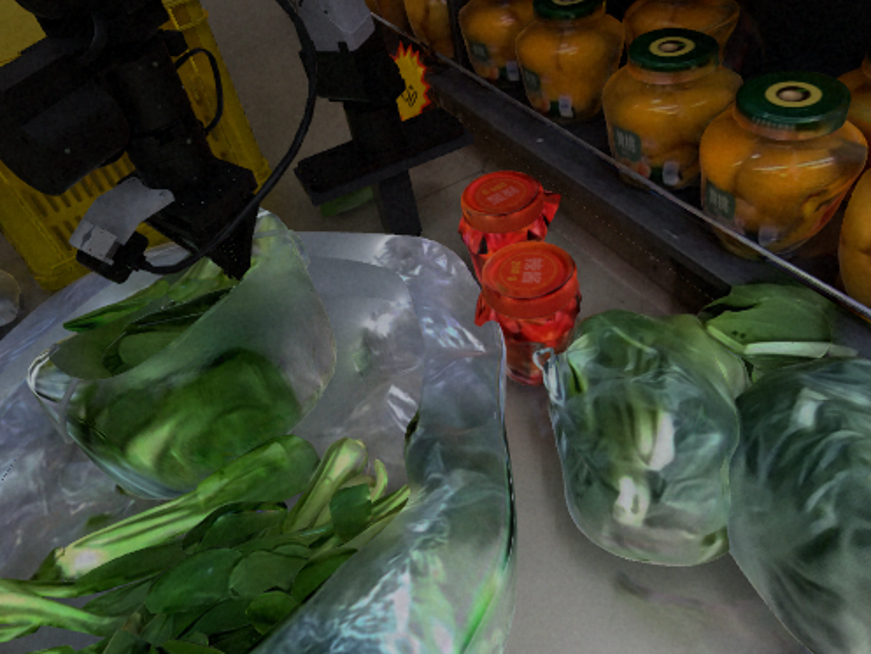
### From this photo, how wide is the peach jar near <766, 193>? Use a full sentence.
Edge to edge, the peach jar near <766, 193> spans 126 mm.

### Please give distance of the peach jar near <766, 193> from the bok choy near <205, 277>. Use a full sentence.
The estimated distance from the bok choy near <205, 277> to the peach jar near <766, 193> is 475 mm.

